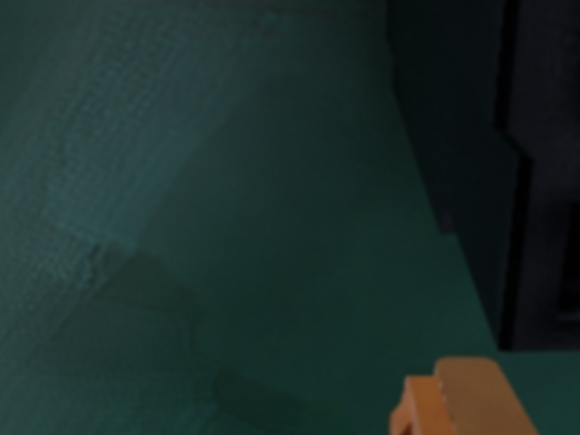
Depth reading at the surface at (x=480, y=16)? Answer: ~11.0 cm
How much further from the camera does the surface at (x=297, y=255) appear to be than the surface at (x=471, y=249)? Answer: ~11.9 cm
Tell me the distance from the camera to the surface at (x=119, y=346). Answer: ~26.0 cm
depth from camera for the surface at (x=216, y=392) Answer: ~26.7 cm
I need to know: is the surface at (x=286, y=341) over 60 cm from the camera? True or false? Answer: false
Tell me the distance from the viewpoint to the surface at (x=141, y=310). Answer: ~25.6 cm
